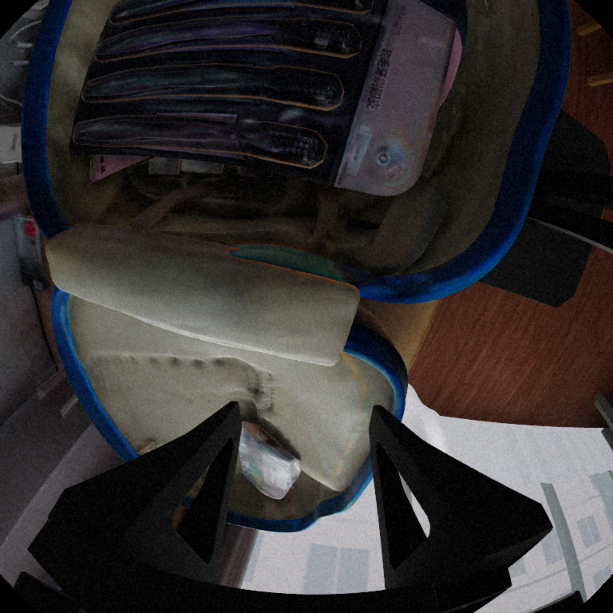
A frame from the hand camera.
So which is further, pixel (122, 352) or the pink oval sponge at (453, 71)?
pixel (122, 352)
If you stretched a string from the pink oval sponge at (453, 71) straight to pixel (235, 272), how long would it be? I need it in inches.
6.1
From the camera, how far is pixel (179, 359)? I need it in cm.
24.4
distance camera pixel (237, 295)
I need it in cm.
11.4
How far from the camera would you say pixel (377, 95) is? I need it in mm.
107
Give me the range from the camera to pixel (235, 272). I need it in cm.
11.3
